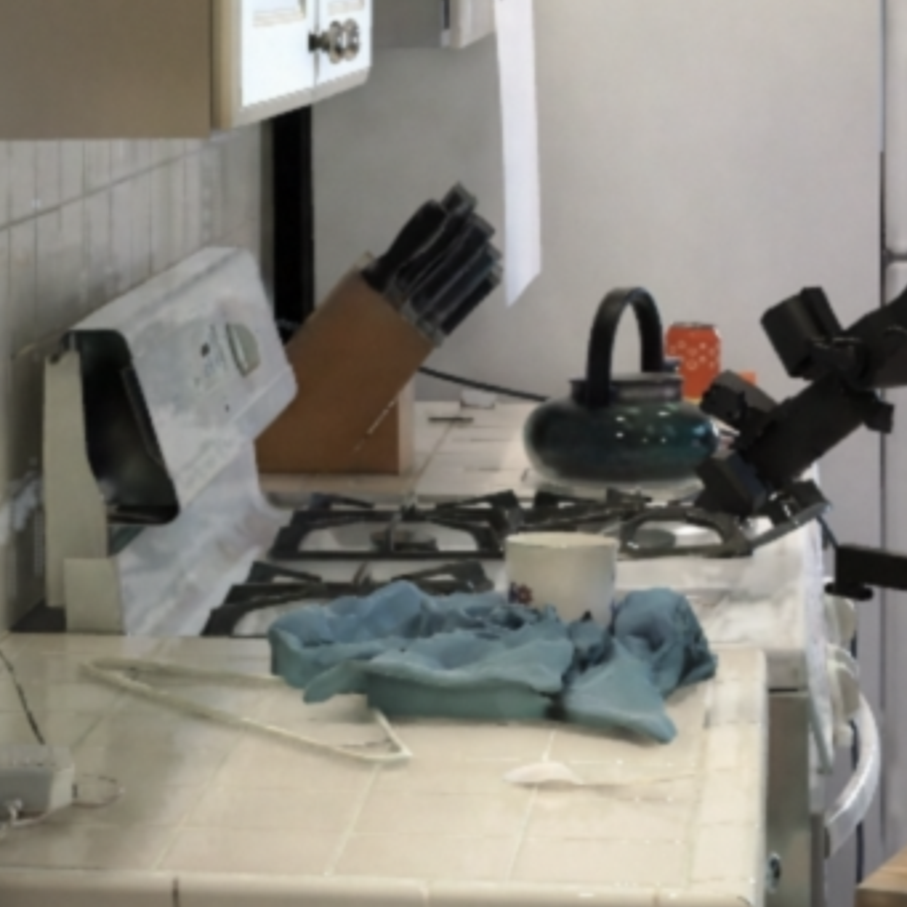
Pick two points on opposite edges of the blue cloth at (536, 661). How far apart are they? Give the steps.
Physical span ≈ 34.4 cm
Endpoints: (271, 654), (715, 667)
Span in the image = √((715 - 271)² + (667 - 654)²) = 444 px
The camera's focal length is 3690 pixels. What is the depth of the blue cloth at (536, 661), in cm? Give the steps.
Depth = focal length · physical span / span in the image = 3690 · 34.4 / 444 = 285.9 cm
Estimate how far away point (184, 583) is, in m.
3.293
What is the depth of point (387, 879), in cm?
226.6
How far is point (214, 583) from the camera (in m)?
3.357
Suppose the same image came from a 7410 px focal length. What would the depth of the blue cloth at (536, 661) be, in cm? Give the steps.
Depth = focal length · physical span / span in the image = 7410 · 34.4 / 444 = 574.1 cm
